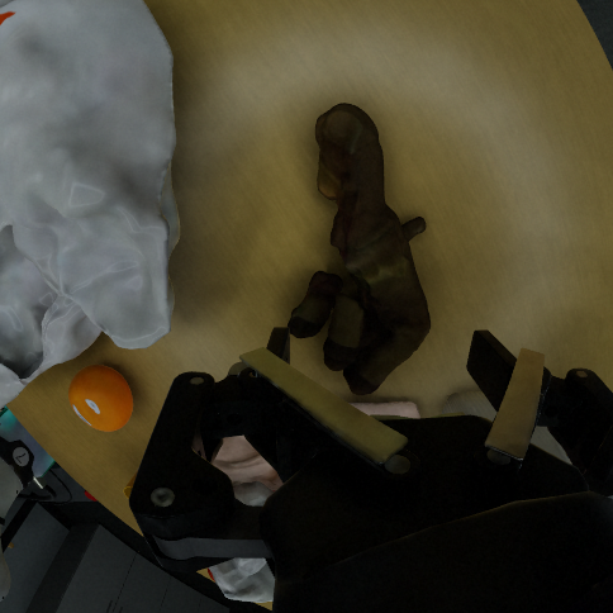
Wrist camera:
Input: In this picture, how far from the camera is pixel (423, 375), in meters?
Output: roughly 0.338 meters
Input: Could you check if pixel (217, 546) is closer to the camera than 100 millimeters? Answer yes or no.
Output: yes
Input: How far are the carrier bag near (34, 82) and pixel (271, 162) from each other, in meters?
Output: roughly 0.191 meters
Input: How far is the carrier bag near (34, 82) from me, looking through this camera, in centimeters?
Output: roughly 14.4 centimeters
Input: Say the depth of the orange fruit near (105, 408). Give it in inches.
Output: roughly 12.4 inches
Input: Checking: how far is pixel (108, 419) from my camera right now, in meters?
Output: roughly 0.318 meters
